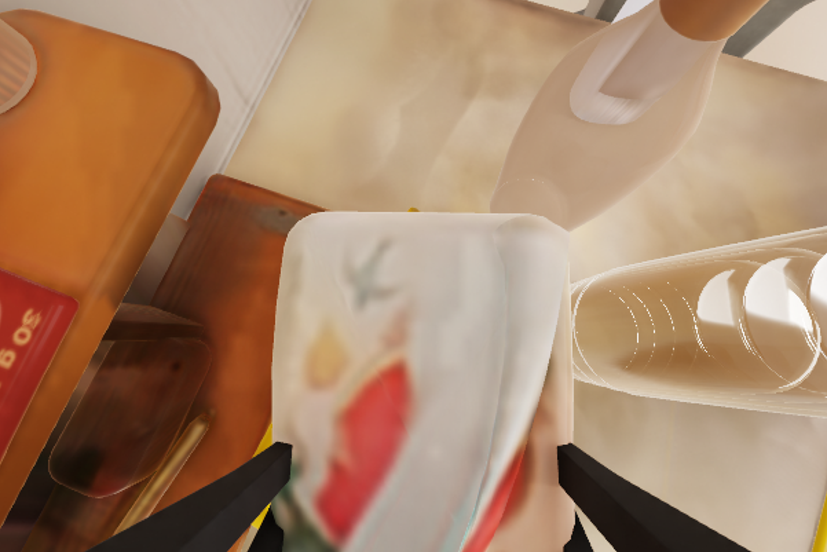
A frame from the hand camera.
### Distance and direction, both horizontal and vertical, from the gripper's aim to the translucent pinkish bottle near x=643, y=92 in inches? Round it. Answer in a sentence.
Adjust 3 inches right and 5 inches up.

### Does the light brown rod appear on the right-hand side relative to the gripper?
No

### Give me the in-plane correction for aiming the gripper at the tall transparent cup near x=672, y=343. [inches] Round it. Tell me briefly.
Roughly 4 inches right and 1 inch up.

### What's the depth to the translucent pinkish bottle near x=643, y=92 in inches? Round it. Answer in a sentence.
I'd say 4 inches.

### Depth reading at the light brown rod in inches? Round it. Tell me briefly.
Somewhere near 8 inches.

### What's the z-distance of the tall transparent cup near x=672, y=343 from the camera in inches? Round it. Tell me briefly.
Approximately 5 inches.

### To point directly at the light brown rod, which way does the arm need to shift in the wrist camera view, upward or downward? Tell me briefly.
Down, as the camera sees it.

